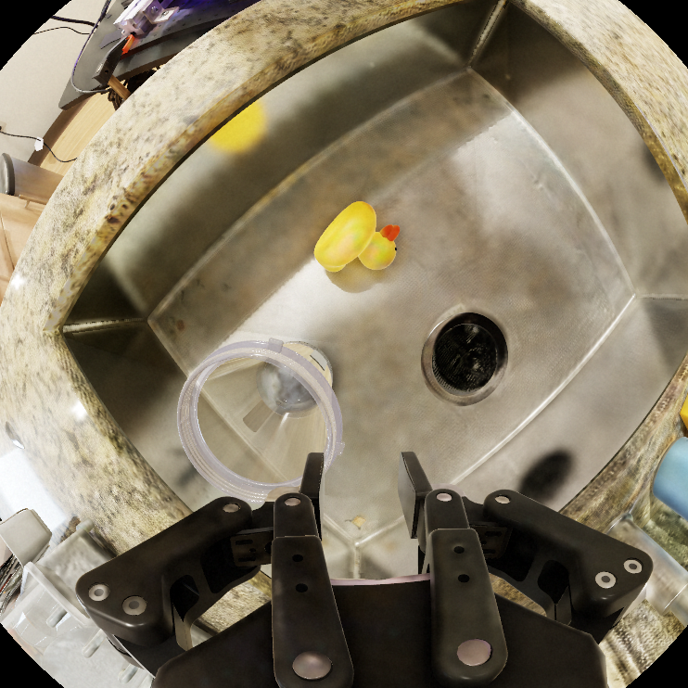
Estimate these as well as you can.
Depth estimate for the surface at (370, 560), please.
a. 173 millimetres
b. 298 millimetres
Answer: b
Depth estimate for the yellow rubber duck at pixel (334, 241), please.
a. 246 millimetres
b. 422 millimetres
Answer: a
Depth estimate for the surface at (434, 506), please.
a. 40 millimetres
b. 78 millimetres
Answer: b
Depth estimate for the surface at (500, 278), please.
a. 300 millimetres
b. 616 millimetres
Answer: a
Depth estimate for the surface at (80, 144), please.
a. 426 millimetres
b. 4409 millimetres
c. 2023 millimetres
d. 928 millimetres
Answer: d
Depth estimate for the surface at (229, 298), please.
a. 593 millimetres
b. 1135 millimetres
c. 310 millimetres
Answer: c
